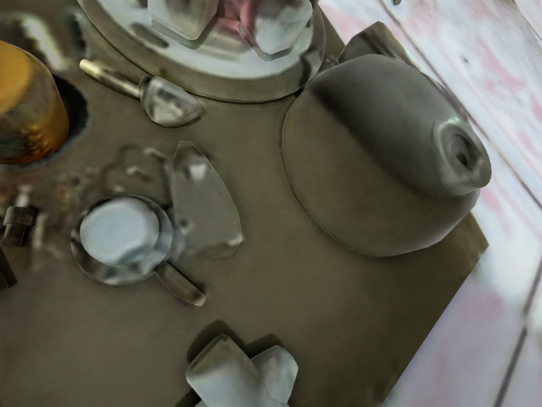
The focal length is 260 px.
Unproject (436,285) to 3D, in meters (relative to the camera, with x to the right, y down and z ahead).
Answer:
(0.084, 0.042, 0.134)

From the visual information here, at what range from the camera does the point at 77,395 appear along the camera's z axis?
72 millimetres

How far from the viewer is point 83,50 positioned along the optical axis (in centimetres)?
10.4

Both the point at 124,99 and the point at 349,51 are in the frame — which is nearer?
the point at 124,99

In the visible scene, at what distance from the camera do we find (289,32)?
0.375 ft

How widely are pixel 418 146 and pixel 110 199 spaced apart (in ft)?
0.335

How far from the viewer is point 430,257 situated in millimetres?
138

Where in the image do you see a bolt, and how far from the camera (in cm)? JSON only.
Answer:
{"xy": [15, 224], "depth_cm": 7.5}

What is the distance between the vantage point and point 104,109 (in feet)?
0.326

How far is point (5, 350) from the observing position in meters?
0.069

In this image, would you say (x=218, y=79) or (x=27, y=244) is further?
(x=218, y=79)

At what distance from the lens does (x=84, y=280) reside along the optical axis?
0.080 meters

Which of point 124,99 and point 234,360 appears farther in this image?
point 124,99

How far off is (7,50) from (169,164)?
0.170 ft

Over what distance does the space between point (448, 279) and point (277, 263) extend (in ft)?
0.319

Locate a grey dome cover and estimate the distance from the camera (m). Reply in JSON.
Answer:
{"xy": [423, 160], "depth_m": 0.093}

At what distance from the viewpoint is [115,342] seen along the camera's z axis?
0.078 m

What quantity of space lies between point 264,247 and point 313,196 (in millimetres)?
29

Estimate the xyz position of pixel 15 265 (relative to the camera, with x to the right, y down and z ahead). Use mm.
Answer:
(-73, 18, 75)
